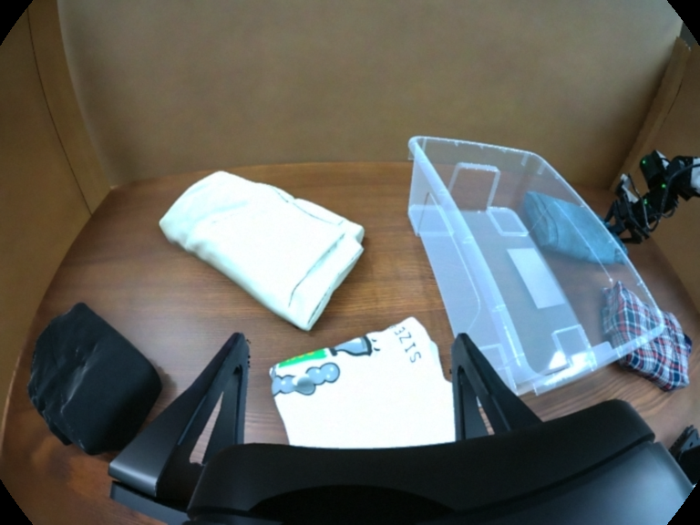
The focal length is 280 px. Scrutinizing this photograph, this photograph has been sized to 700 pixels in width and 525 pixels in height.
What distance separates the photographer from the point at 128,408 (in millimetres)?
206

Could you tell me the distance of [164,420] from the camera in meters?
0.067

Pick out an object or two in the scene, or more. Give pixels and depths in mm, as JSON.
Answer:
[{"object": "clear plastic container", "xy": [547, 290], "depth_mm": 381}, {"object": "folded black cloth", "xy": [108, 375], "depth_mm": 210}, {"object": "folded cream trousers", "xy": [266, 244], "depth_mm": 374}]

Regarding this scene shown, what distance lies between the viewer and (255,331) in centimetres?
32.9

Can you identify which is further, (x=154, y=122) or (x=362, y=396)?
(x=154, y=122)

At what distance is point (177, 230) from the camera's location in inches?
15.48

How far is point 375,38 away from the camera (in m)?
0.398

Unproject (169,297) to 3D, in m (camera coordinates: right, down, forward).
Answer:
(-0.260, 0.050, 0.349)

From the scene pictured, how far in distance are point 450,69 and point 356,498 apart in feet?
2.022

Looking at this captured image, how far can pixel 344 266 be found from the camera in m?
0.358

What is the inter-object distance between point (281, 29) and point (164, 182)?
41.9 centimetres

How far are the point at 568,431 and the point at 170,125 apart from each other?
681mm

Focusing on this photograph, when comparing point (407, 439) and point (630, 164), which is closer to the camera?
point (407, 439)

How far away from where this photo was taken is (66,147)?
0.351m

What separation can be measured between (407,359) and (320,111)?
477 millimetres

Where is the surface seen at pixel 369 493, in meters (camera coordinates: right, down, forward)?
(0.001, 0.017, 0.016)

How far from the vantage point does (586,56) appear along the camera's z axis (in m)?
0.371

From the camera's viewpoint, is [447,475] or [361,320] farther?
[361,320]
